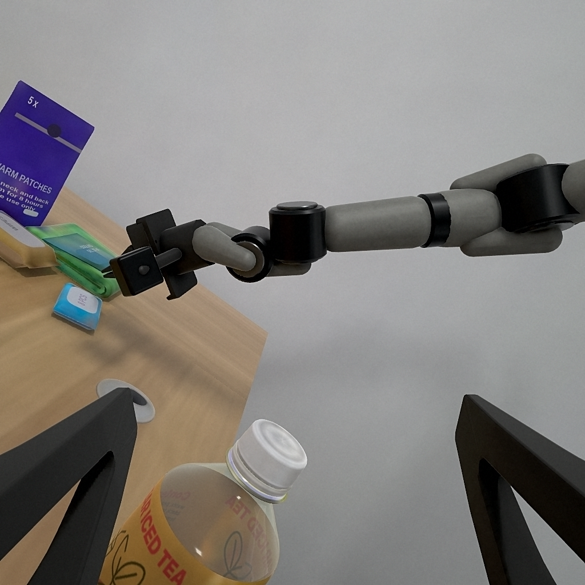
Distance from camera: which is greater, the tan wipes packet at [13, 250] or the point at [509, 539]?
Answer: The farther one is the tan wipes packet at [13, 250].
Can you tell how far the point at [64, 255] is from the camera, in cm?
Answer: Estimated at 68.0 centimeters.
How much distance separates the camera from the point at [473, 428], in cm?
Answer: I'd estimate 10.7 centimeters.
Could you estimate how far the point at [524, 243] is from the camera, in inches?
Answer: Approximately 21.8 inches.
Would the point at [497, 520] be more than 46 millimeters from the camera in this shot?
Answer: yes
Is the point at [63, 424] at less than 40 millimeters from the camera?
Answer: no
